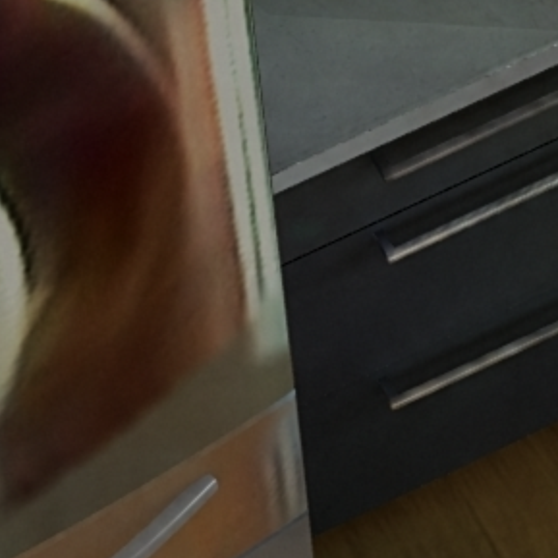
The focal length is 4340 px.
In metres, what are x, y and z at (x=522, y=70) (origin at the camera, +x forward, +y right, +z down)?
(4.277, 0.240, -0.205)

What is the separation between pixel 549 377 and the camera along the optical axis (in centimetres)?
489.6

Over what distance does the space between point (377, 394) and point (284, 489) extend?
18.37 inches

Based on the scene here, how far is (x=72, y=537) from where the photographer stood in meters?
4.10

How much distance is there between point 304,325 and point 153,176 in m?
0.86

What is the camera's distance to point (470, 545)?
16.408 ft

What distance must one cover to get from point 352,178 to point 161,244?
58.4 centimetres

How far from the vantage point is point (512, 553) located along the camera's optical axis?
4.99m

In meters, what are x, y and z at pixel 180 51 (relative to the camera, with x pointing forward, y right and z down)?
(3.560, -0.081, -0.187)

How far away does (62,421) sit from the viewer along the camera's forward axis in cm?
391.5

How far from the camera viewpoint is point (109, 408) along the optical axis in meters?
3.94

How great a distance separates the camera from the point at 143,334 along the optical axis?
3879 mm

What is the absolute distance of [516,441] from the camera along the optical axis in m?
4.99

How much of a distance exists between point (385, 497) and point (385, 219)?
602 mm

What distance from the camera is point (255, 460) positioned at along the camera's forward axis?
13.771 feet

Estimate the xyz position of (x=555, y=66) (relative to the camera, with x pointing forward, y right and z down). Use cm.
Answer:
(434.2, 27.6, -21.2)
